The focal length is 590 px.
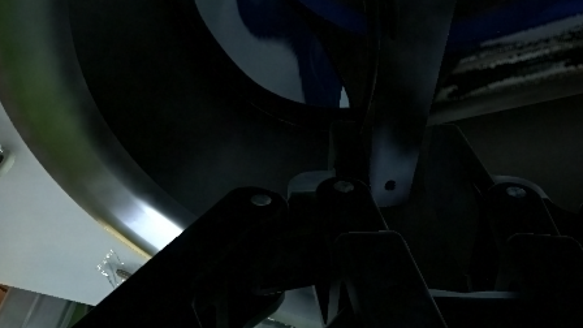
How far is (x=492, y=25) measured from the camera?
16.7cm

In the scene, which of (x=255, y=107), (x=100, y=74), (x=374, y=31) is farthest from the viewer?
(x=255, y=107)

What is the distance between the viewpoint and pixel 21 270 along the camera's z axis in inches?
20.73

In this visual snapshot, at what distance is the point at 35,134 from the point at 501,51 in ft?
0.413

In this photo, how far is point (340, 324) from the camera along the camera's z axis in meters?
0.096

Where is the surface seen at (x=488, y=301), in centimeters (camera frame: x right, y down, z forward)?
(3.4, 2.4, 10.2)

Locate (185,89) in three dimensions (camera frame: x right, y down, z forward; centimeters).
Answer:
(-3.0, -2.1, 16.8)

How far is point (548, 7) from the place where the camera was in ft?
0.522

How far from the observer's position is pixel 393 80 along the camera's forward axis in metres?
0.170

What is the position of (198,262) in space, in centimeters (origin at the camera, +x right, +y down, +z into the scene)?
(-1.6, 1.7, 10.4)

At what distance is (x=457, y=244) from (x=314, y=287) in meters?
0.038

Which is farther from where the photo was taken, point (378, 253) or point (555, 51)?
point (555, 51)

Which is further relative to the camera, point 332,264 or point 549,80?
point 549,80

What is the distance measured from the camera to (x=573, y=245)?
0.346 feet

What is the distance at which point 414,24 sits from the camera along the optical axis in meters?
0.163

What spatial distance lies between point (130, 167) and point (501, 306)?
91mm

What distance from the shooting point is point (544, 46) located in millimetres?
165

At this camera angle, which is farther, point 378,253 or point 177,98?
point 177,98

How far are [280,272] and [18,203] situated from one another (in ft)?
1.137

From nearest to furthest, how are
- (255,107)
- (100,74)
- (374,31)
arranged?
(100,74) < (374,31) < (255,107)

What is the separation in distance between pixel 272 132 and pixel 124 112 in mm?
62

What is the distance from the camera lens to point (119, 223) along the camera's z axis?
0.484 feet

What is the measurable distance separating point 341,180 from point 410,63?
0.054 m
